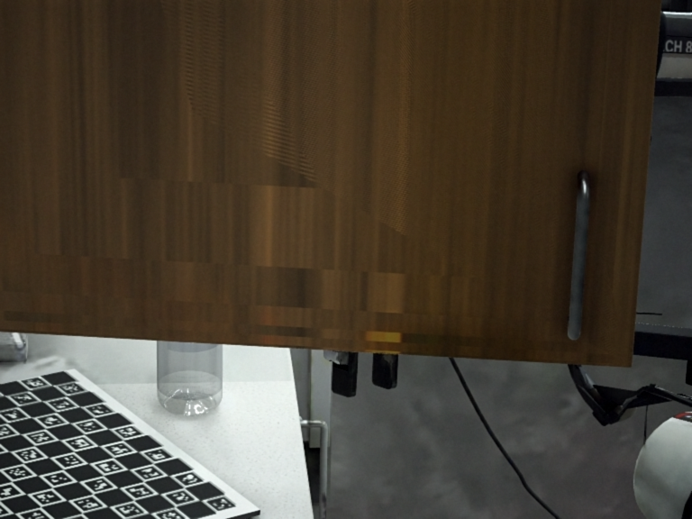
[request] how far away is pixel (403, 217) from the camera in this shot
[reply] About 1.51 m.
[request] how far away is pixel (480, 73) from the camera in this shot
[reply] About 1.47 m.
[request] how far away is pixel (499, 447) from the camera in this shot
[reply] About 2.29 m.
